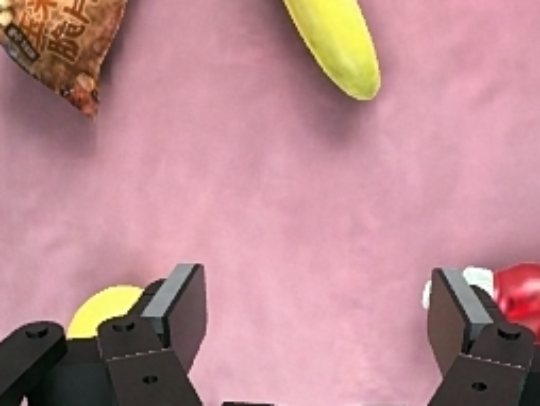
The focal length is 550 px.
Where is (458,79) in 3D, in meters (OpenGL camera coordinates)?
(0.101, 0.067, -0.281)

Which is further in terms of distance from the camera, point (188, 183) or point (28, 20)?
point (188, 183)

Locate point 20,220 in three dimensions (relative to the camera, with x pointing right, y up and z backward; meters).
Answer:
(-0.179, -0.012, -0.367)

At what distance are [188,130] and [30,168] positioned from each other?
0.400ft

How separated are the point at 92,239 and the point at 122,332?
26.3cm

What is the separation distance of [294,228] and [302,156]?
4.4 cm

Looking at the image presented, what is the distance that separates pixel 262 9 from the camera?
29.4cm

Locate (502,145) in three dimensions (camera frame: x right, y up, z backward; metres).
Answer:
(0.128, 0.032, -0.284)

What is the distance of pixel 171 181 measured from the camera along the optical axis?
13.11 inches

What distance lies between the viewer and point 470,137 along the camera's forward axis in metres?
0.29

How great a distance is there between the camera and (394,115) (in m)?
0.29

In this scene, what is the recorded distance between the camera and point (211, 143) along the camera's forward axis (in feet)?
1.05

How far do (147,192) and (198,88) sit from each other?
73 mm

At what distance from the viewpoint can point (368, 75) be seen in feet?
0.88

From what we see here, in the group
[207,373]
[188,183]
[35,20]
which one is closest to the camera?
[35,20]

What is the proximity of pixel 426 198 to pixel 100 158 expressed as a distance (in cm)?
20.2

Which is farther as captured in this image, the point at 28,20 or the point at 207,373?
the point at 207,373

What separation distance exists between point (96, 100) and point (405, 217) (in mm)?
192

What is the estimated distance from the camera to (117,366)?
87mm

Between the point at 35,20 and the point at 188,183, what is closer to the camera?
the point at 35,20

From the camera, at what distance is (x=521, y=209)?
0.29m

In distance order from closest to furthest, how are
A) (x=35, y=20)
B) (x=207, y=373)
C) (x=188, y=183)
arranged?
(x=35, y=20)
(x=188, y=183)
(x=207, y=373)

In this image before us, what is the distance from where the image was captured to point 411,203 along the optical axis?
30.4cm
